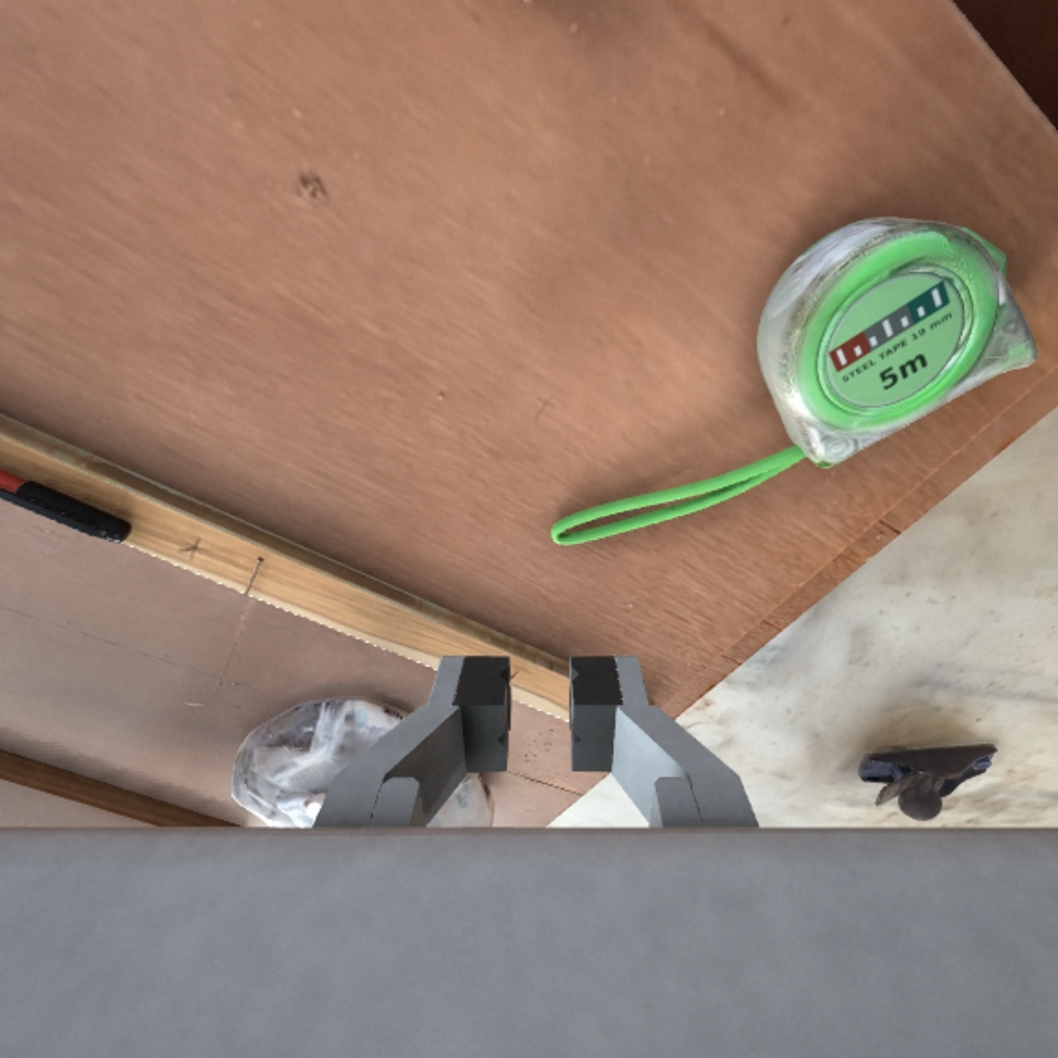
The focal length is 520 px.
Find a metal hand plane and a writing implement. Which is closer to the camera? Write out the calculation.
Metal hand plane: pixel (926, 772), depth ≈ 52.5 cm
Writing implement: pixel (41, 504), depth ≈ 19.2 cm
Depths: 19.2 < 52.5
Closer: writing implement
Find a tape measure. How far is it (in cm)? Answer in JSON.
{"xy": [921, 316], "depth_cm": 15.2}
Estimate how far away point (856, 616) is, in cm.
44.1
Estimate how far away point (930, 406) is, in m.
0.167
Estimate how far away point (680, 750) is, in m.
0.087
